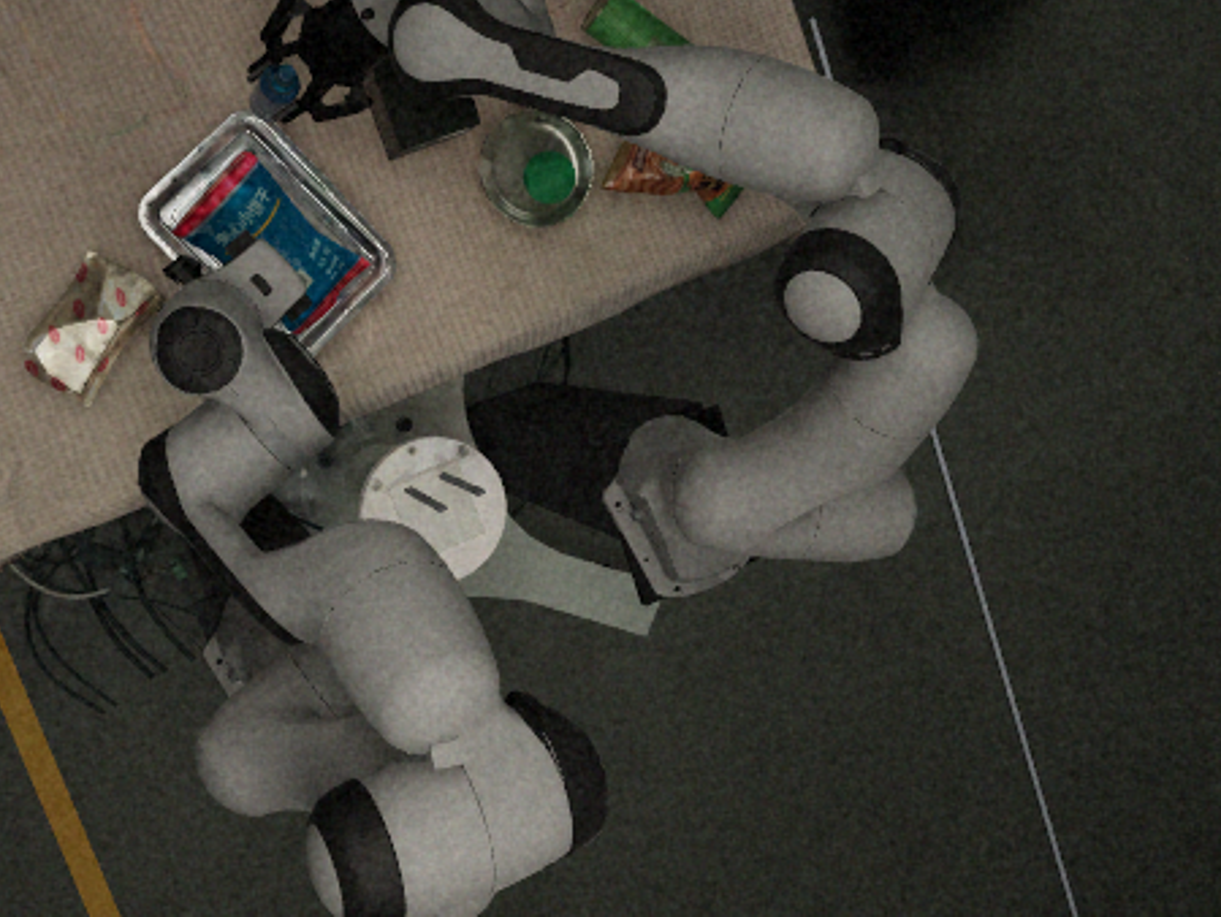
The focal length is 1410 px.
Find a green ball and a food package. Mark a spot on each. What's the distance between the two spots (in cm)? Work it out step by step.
Green ball: pixel (549, 169), depth ≈ 161.6 cm
Food package: pixel (101, 297), depth ≈ 151.0 cm
Gap in the image plane ≈ 50.5 cm
Depth gap = 161.6 - 151.0 = 10.6 cm
Distance = √(gap in the image plane² + depth gap²) = √(50.5² + 10.6²) = 51.6 cm
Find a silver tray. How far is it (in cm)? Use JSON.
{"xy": [156, 204], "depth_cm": 153.9}
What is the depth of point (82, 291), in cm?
151.2
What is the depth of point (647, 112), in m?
1.147
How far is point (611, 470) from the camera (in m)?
1.709
